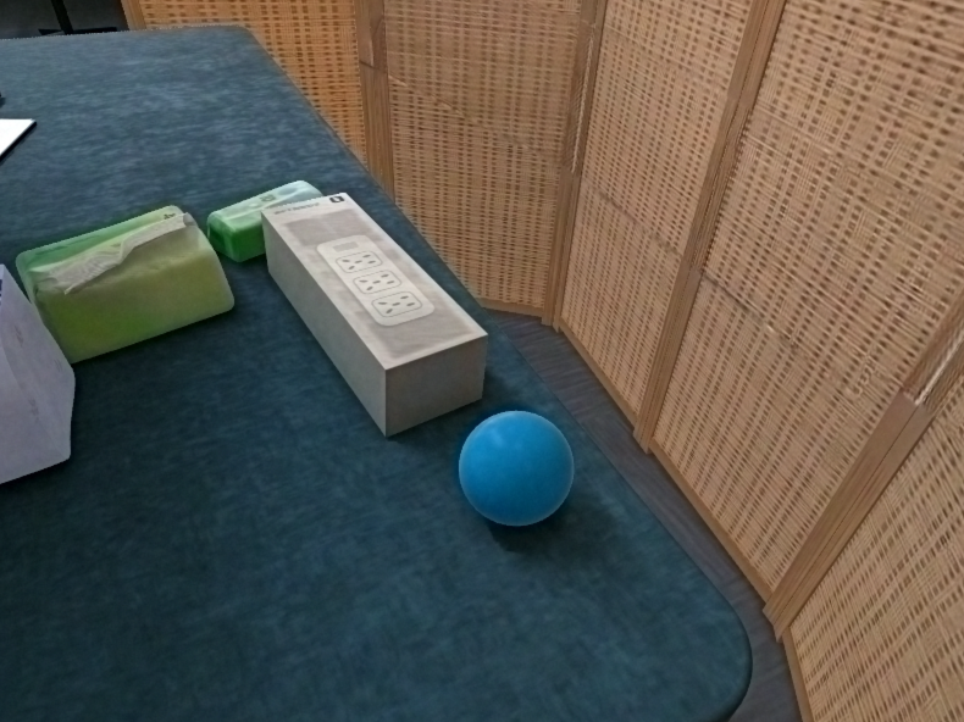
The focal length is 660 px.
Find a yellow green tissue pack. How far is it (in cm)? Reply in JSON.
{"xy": [165, 285], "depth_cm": 49.9}
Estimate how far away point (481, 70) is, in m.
1.459
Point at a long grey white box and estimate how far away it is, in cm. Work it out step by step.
Position in the image: (336, 266)
Opposite edges: (318, 341), (422, 268)
Size in the image = √((422 - 318)² + (341 - 268)²) = 127 px
Physical size ≈ 10.0 cm
Distance = focal length × physical size / size in the image = 660 × 10.0 / 127 = 52.0 cm
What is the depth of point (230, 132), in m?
0.834
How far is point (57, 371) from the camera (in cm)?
44.2
